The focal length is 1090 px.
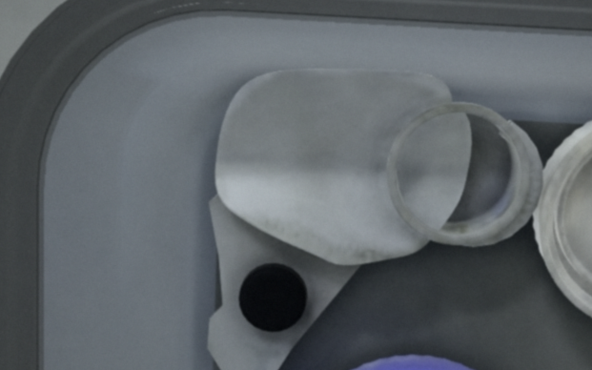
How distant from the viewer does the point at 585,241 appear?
0.163 metres

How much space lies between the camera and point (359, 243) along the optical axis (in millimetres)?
157

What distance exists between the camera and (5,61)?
16.9 centimetres

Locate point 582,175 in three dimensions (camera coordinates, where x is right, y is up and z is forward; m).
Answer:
(0.043, 0.001, 0.162)

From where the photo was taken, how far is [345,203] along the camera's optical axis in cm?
15.9

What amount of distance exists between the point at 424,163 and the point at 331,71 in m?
0.021

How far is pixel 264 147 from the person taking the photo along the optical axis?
0.160 metres

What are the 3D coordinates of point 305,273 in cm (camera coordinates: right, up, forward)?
(0.1, -1.3, 16.3)

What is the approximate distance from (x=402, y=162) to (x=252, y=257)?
2.7cm

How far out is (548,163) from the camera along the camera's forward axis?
0.528ft

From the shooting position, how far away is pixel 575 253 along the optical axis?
16.4 centimetres

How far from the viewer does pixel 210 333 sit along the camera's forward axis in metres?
0.167
